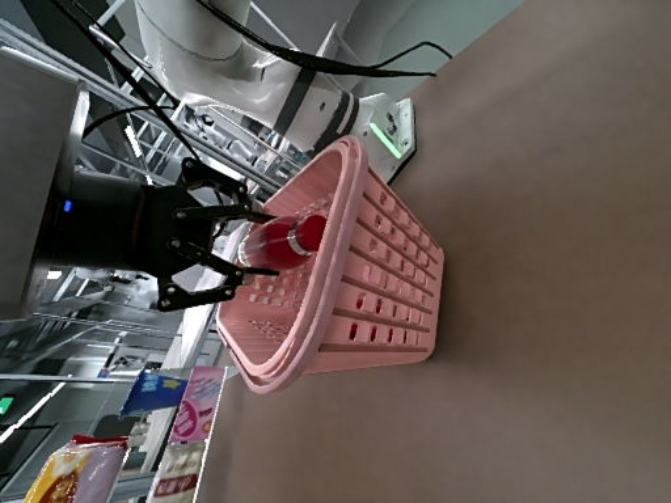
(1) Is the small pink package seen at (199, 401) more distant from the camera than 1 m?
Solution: No.
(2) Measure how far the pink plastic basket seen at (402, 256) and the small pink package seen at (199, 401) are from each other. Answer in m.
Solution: 0.596
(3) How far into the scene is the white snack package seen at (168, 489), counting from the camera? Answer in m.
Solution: 0.397
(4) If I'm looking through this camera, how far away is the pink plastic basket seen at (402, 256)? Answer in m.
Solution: 0.183
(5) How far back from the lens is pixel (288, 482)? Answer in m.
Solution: 0.305
